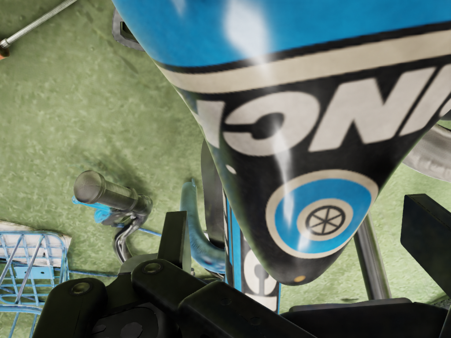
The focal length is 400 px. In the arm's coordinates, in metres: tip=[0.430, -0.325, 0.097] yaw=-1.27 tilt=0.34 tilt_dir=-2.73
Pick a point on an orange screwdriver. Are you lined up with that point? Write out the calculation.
Orange screwdriver: pixel (5, 45)
Where the gripper would land: (275, 167)
Offset right in the picture: about -0.245 m
Offset up in the picture: about -0.048 m, ignoring height (the point only appears above the landing spot because of the viewpoint)
Picture right, in the arm's axes = (cos(yaw), sin(yaw)) = (cos(-1.27), sin(-1.27)) = (0.296, -0.955)
Picture up, in the arm's axes = (-sin(yaw), cos(yaw)) = (0.955, 0.296)
Move = offset right * picture right + offset up * picture up = -0.245 * (0.296, -0.955) + (-0.048) * (0.955, 0.296) = (-0.118, 0.220) m
New position = tip + move = (0.430, -0.325) + (-0.118, 0.220) = (0.312, -0.105) m
Length of the move = sqrt((-0.118)^2 + 0.220^2) = 0.250 m
Lined up (within 0.02 m)? 0.250 >= 0.02, so no
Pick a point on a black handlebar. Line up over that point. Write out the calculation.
Black handlebar: pixel (127, 200)
Where the gripper would land: (275, 167)
Offset right in the picture: about -0.139 m
Offset up in the picture: about -0.252 m
Picture right, in the arm's axes = (cos(yaw), sin(yaw)) = (cos(-1.27), sin(-1.27)) = (0.296, -0.955)
Picture up, in the arm's axes = (-sin(yaw), cos(yaw)) = (0.955, 0.296)
Move = offset right * picture right + offset up * picture up = -0.139 * (0.296, -0.955) + (-0.252) * (0.955, 0.296) = (-0.282, 0.058) m
New position = tip + move = (0.430, -0.325) + (-0.282, 0.058) = (0.148, -0.267) m
Length of the move = sqrt((-0.282)^2 + 0.058^2) = 0.288 m
Lined up already (within 0.02 m)? 0.288 >= 0.02, so no
